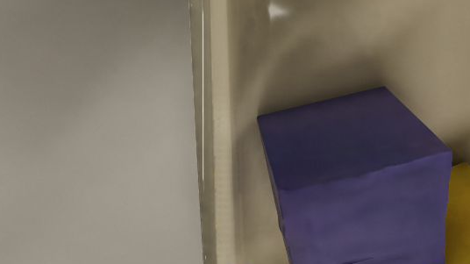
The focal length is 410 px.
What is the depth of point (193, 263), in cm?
27.6
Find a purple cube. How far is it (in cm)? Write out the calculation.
Pixel: (379, 209)
Edge pixels: (277, 210), (451, 169)
Span in pixels = √((451 − 277)² + (210 − 169)²) = 179 px
Real span ≈ 6.2 cm
Depth = focal length × real span ÷ span in pixels = 410 × 6.2 ÷ 179 = 14.2 cm
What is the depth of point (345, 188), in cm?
14.1
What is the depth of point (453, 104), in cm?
19.5
